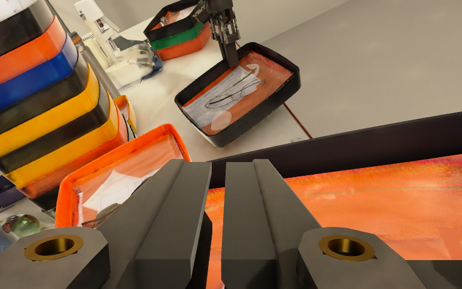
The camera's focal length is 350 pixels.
Compared with the fingertips, the point at (331,167) sits off to the side by 0.061 m right.
The left/right gap between the gripper fingers and the point at (412,249) measures 0.087 m right.
In the gripper's forward direction, the gap from the tips to the point at (412,249) measures 0.053 m.
For the jaws to point directly at the point at (412,249), the camera frame direction is down.
